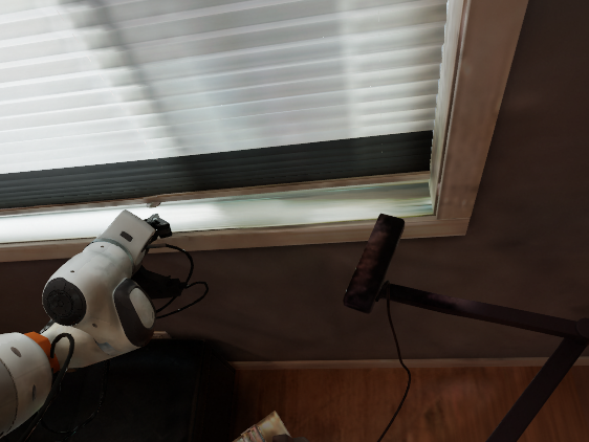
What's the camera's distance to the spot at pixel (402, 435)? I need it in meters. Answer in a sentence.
It's about 1.6 meters away.

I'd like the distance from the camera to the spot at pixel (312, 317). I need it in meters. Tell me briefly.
About 1.3 meters from the camera.

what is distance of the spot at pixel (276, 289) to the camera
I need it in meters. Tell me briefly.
Depth: 1.2 meters.

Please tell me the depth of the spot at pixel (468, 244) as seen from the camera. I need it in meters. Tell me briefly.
Roughly 1.0 meters from the viewpoint.

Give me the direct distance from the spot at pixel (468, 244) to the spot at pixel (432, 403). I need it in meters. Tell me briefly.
About 0.9 meters.

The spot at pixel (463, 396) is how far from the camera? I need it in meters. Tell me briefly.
Estimated at 1.6 meters.

